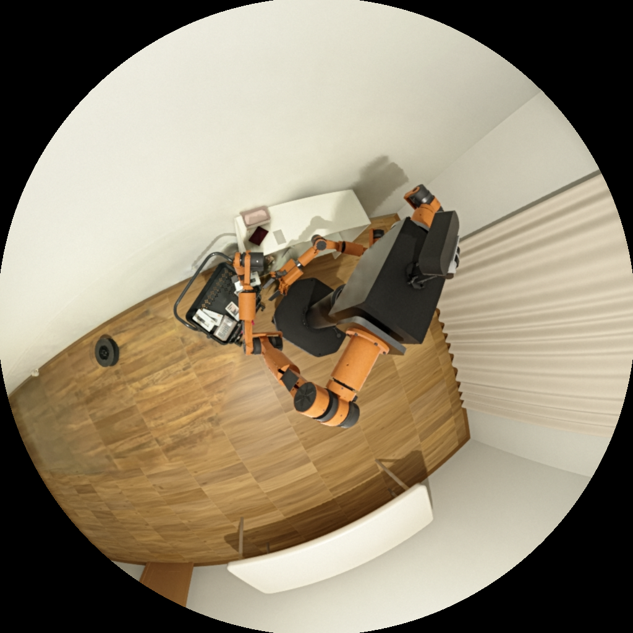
(1) Does point [266, 431] sit beyond the 0.77 m mark from the camera?
Solution: yes
(2) What distance separates the pink plastic basket at [261, 219] from the camera in metres? Digits only.
Solution: 1.14
(3) So how far away from us is the black spool at [105, 356] in this picture in metres? Digits only.
Solution: 1.34
(4) i need the depth for point [213, 464]
I need it in metres. Digits only.
Solution: 1.54
(5) From the camera's point of view, is point [448, 290] or point [180, 402] farther away?
Solution: point [448, 290]
(6) From where the camera sits, does point [424, 371] lie nearer than point [117, 319]?
Solution: no
(7) What's the depth to point [198, 403] in metres? Digits only.
Solution: 1.59
